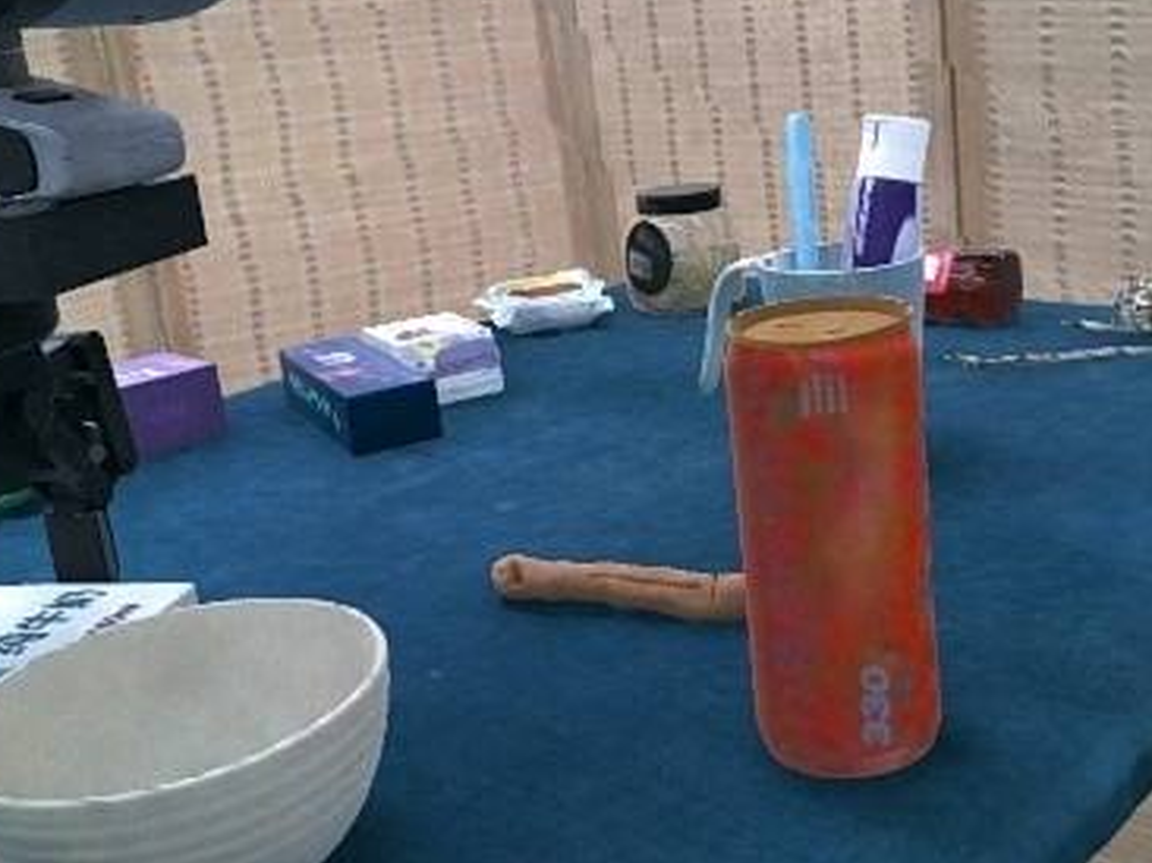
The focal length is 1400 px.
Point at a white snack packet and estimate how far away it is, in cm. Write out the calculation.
Location: (527, 310)
Opposite edges: (491, 311), (600, 293)
Size in pixels = sqrt((600 - 491)^2 + (311 - 293)^2) = 110 px
Real size ≈ 8.7 cm
Depth = focal length * real size / size in pixels = 1400 * 8.7 / 110 = 110.7 cm
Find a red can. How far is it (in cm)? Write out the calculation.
Location: (838, 480)
Opposite edges: (819, 296), (846, 777)
Size in pixels = sqrt((846 - 819)^2 + (777 - 296)^2) = 482 px
Real size ≈ 14.5 cm
Depth = focal length * real size / size in pixels = 1400 * 14.5 / 482 = 42.1 cm
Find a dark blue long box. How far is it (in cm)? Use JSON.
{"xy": [382, 401], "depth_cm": 79.0}
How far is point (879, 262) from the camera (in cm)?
67.2
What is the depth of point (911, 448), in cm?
40.0
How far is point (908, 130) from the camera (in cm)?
66.8
